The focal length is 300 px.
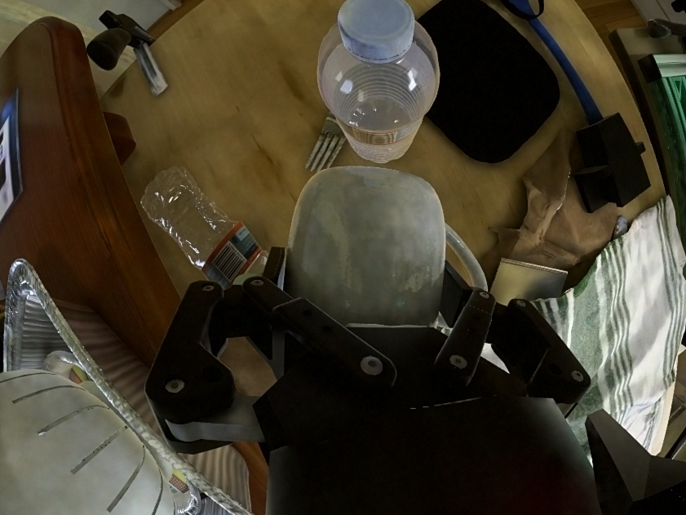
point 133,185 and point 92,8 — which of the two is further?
point 92,8

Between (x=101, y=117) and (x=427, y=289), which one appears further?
(x=101, y=117)

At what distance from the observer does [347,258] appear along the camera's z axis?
0.118 metres

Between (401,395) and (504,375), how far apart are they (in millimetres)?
38

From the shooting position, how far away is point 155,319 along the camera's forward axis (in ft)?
0.566

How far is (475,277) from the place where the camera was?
16.8cm

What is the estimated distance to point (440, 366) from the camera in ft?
0.254

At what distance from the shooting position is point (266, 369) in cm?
33.8

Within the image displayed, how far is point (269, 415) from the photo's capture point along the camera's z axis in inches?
2.51

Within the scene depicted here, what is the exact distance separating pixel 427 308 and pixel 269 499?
99 mm

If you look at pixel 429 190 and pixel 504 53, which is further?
pixel 504 53

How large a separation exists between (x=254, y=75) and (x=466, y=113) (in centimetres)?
22.3

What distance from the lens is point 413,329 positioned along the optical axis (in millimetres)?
102

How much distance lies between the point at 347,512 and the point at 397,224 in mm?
100

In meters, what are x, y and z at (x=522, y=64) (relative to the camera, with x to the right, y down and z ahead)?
(0.190, -0.197, 0.234)

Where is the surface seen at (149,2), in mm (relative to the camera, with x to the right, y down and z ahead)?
(-979, -1363, 963)

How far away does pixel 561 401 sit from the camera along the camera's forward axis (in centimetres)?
7.8
